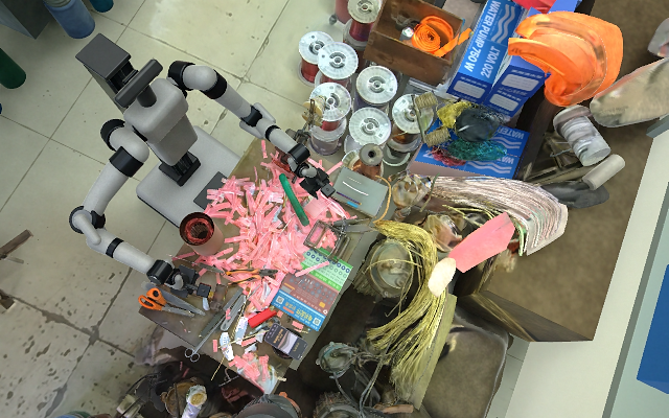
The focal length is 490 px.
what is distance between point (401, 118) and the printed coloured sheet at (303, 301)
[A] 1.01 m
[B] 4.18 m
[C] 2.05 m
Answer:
[A]
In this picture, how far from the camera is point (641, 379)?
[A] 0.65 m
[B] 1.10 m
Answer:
[B]
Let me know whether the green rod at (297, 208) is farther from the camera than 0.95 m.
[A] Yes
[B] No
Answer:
[A]
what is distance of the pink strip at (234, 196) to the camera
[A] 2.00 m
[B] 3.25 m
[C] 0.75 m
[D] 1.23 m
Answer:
[A]
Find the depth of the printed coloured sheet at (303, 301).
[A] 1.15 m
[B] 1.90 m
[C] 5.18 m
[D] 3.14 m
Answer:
[B]
